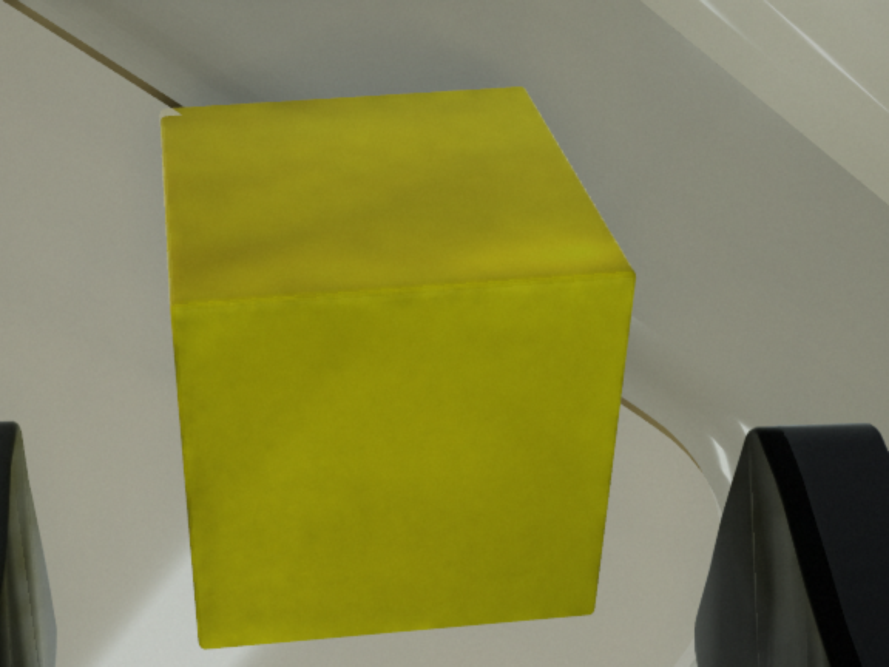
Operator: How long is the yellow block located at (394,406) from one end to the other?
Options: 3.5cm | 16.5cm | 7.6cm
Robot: 3.5cm
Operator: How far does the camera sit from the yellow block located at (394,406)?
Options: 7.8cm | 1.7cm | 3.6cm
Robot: 7.8cm
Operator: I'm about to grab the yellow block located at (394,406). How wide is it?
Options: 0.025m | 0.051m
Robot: 0.025m
